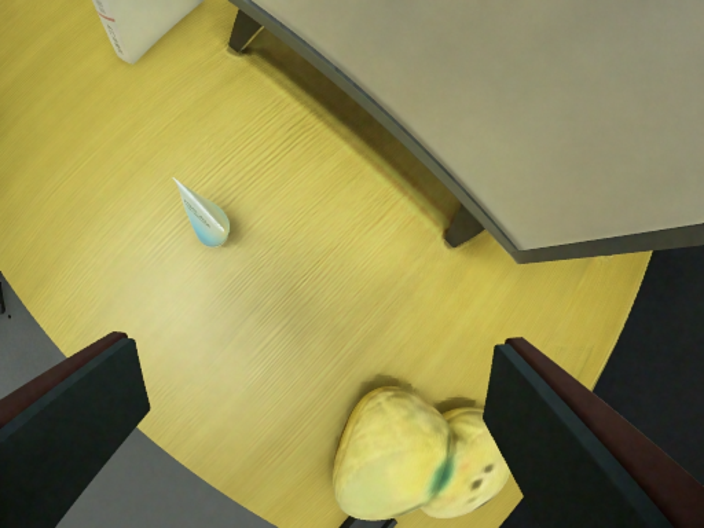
Question: Quick one: depth of the yellow plush toy at 426,459?
Answer: 31 cm

Question: How far away from the viewer does the spot at pixel 600,46 sit?
Answer: 11 cm

Question: Which of these two is further from the camera: the spot at pixel 600,204, the spot at pixel 657,61?
Answer: The spot at pixel 600,204

Question: Identify whichever of the spot at pixel 649,186 and the spot at pixel 352,415 lies farther from the camera.
Answer: The spot at pixel 352,415

